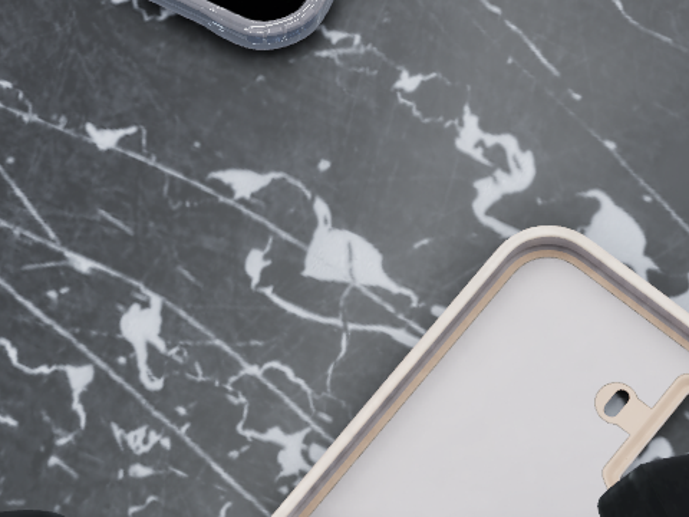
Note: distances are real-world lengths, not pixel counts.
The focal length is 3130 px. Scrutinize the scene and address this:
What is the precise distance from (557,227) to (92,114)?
0.369 ft

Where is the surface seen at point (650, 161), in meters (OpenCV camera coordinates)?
(0.071, -0.022, 0.726)

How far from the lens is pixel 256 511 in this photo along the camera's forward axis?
70.2 cm

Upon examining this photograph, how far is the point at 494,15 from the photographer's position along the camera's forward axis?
2.419 ft

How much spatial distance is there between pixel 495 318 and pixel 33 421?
10.7 cm

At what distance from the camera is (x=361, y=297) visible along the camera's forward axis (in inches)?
28.22

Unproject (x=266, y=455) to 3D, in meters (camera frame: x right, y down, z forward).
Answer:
(-0.018, 0.044, 0.706)

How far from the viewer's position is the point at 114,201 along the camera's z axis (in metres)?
0.725

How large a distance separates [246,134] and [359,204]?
32 mm

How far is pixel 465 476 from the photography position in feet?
2.295

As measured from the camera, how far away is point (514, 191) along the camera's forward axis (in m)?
0.724

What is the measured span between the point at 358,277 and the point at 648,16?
93 mm

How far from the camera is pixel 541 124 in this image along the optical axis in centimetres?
72.9

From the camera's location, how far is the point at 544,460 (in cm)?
70.0

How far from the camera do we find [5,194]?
72.6 cm

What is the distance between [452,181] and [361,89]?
0.031 m

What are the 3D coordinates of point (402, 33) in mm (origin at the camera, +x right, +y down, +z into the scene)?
(14, -53, 736)
